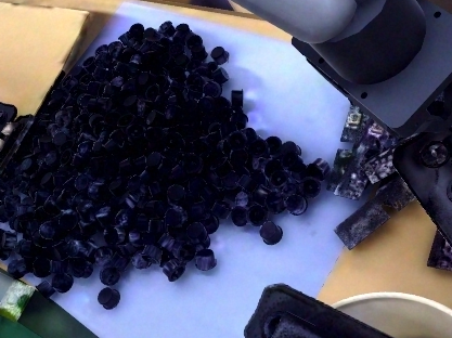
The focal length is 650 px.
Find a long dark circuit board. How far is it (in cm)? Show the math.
Location: (367, 215)
Edge pixels: (366, 202), (383, 224)
Apparent size = √((383 − 366)² + (224 − 202)²) = 28 px
Real size ≈ 2.5 cm
Distance = focal length × real size ÷ apparent size = 650 × 2.5 ÷ 28 = 58.0 cm
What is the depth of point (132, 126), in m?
0.665
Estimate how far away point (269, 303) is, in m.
0.449
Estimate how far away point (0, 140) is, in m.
0.774
